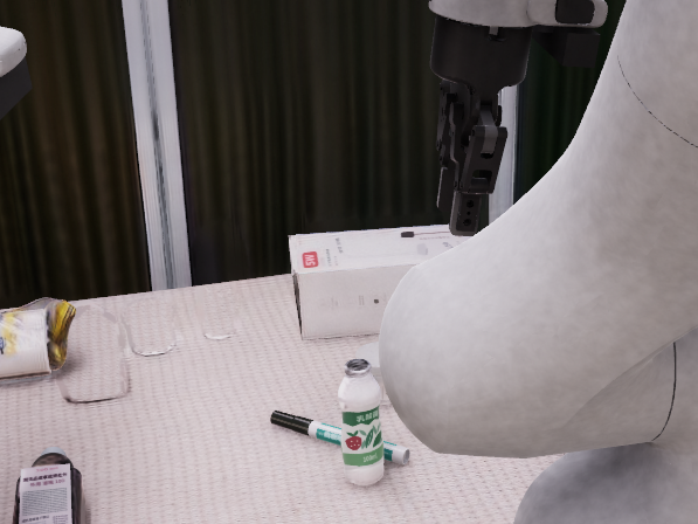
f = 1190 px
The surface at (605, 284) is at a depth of 0.497 m.
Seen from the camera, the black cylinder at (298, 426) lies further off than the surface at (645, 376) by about 0.584 m.
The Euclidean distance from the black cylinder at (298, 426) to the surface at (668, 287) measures 0.690 m.
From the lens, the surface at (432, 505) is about 1.031 m away.
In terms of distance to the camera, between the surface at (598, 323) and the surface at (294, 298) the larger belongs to the surface at (294, 298).
